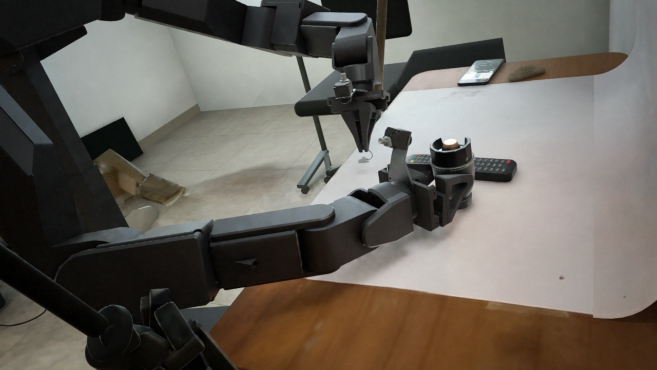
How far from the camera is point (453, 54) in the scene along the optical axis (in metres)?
1.510

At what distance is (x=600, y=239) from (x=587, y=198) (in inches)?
3.68

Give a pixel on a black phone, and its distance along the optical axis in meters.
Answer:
(486, 73), 1.160 meters

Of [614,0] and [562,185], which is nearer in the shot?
[562,185]

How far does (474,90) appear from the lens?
43.86 inches

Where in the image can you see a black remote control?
(498,170)

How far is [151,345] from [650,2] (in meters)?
0.819

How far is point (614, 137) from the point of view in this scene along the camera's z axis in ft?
2.535

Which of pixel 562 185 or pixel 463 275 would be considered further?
pixel 562 185

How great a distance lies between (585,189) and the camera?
2.242ft

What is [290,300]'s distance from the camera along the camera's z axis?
63.0cm

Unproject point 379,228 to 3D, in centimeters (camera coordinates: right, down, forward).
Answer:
(6.3, 5.4, 60.0)

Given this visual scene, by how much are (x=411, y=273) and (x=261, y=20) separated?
2.215 ft

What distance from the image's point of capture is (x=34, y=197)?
539mm

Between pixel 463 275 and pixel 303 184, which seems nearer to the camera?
pixel 463 275

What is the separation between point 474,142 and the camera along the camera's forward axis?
0.890 metres

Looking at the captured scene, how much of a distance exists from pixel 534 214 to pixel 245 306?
41.1 cm

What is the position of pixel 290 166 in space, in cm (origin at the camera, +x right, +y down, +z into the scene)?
(-22.0, -10.8, 278.2)

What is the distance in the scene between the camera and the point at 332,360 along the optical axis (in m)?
0.528
